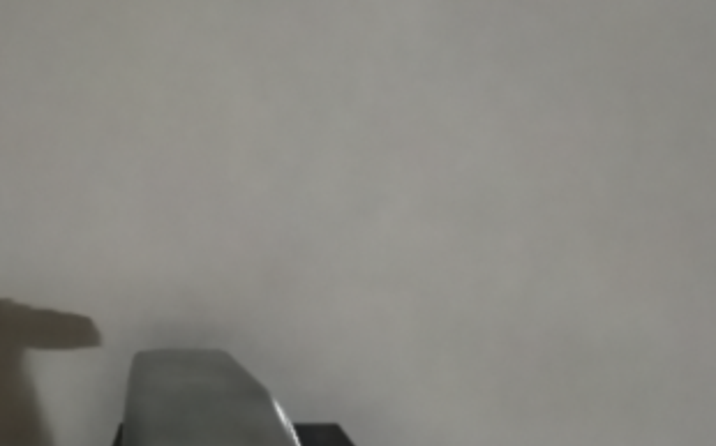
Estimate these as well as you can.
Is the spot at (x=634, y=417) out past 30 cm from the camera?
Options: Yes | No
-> No
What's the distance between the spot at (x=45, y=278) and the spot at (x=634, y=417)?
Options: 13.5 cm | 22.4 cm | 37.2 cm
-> 13.5 cm
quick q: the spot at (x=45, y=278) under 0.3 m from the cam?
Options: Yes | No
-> Yes
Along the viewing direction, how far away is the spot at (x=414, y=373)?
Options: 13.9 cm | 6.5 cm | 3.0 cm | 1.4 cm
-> 13.9 cm
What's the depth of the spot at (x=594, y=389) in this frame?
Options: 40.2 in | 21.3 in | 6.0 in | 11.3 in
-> 6.0 in
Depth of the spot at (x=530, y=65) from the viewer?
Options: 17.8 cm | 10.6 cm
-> 17.8 cm
